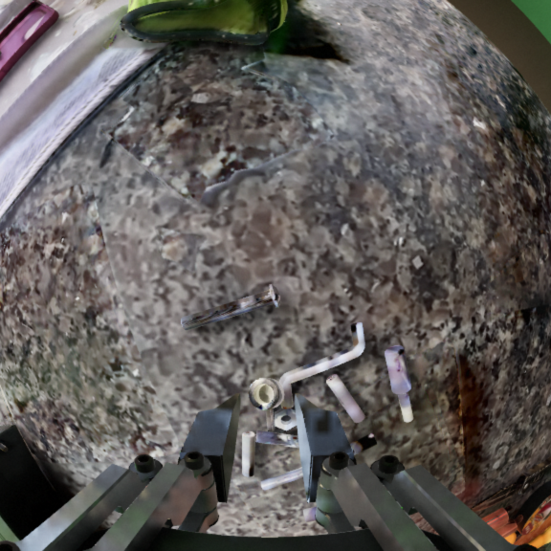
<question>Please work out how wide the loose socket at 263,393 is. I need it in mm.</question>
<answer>~17 mm</answer>
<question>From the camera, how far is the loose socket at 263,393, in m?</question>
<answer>~0.140 m</answer>
